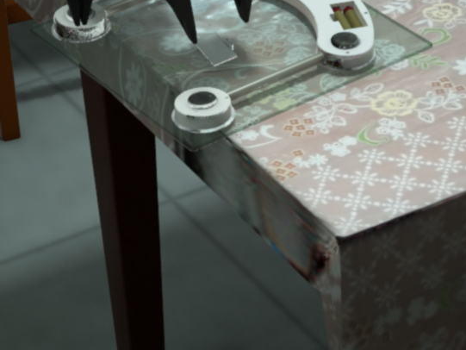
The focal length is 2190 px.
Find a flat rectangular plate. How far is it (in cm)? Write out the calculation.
Position in the image: (215, 54)
Opposite edges: (203, 53), (231, 42)
Size in the image = √((231 − 203)² + (53 − 42)²) = 30 px
Real size ≈ 2.8 cm
Distance = focal length × real size / size in the image = 2190 × 2.8 / 30 = 204.4 cm
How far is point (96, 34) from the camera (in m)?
1.999
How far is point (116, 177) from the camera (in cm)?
257.2
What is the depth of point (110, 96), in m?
2.512
